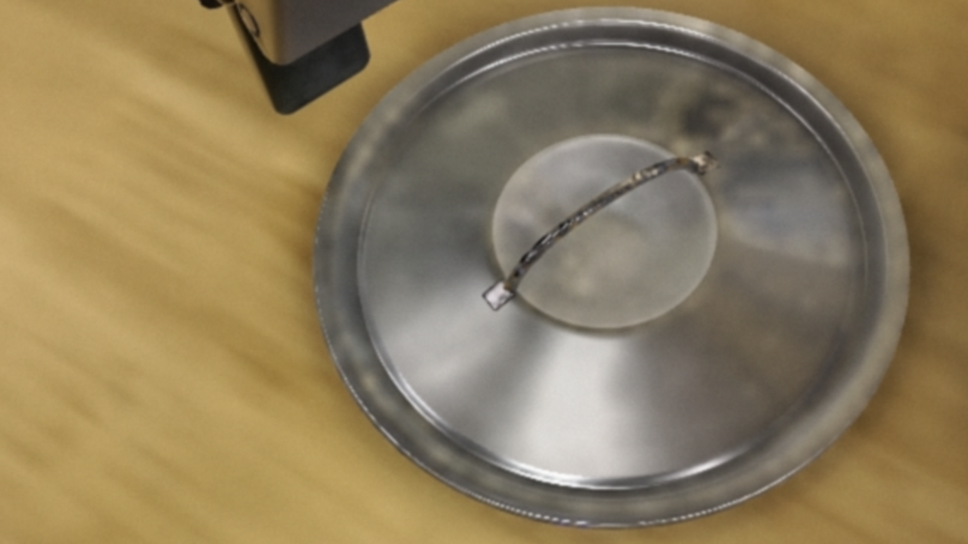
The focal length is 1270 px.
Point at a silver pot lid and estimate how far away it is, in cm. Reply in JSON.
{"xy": [683, 285], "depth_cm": 25.0}
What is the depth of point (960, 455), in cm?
23.5
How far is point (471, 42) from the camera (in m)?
0.289
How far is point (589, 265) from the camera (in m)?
0.262
